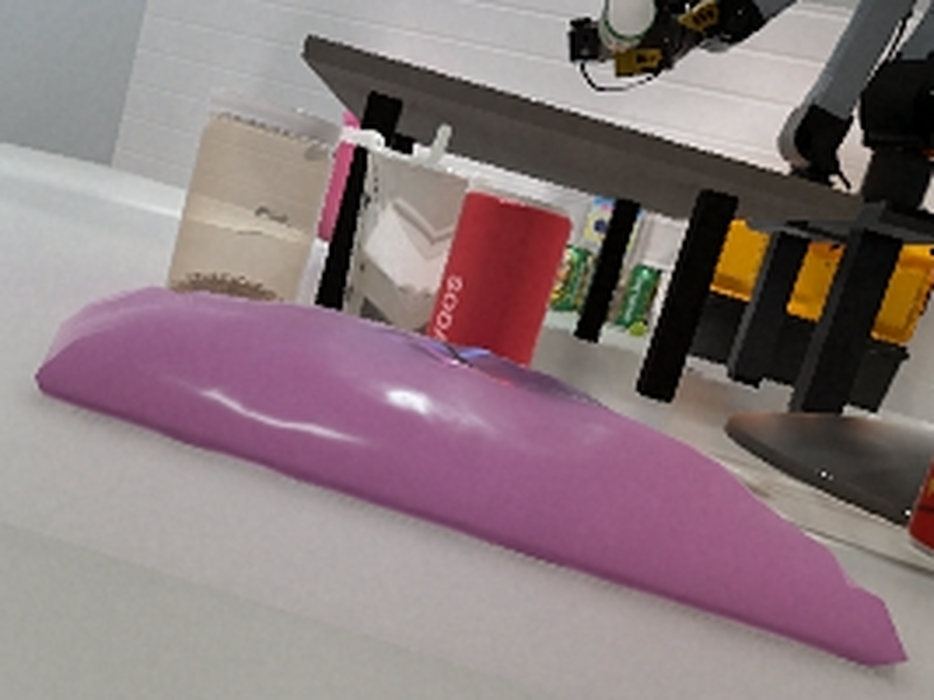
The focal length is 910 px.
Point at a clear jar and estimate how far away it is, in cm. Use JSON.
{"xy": [225, 215], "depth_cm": 56.9}
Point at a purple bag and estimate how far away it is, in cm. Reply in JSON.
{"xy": [274, 400], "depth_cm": 35.1}
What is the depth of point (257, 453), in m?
0.334
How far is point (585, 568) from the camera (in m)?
0.320
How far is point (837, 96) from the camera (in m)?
1.177
